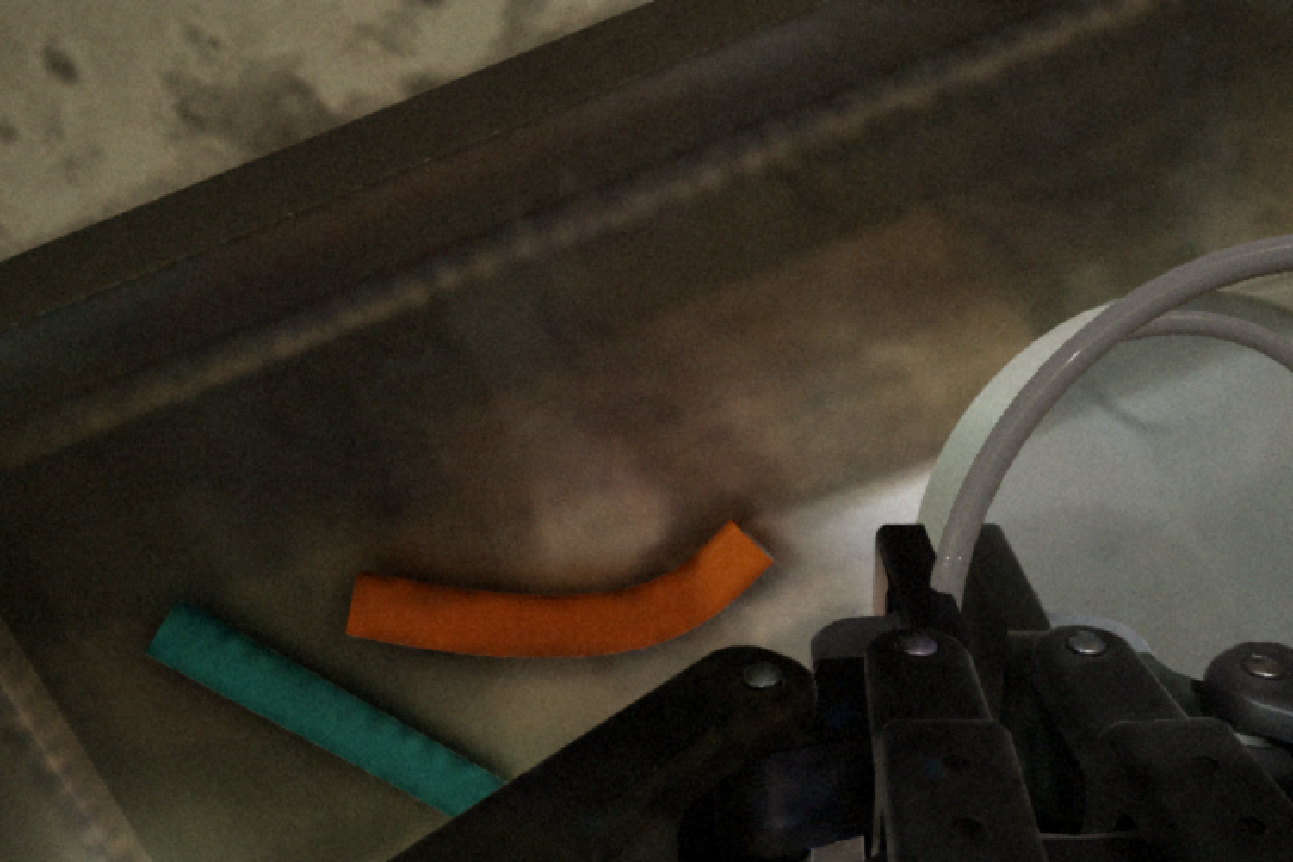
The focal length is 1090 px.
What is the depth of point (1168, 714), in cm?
11.2
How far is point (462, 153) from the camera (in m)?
0.159
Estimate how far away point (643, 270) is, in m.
0.263
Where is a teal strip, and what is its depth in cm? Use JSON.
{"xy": [403, 752], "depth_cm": 28.1}
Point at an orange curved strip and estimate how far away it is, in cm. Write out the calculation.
Location: (636, 606)
Edge pixels: (347, 633), (762, 573)
Size in the image = sqrt((762 - 347)^2 + (633 - 573)^2) = 419 px
True size: about 10.4 cm
Distance = focal length * true size / size in the image = 1090 * 10.4 / 419 = 27.1 cm
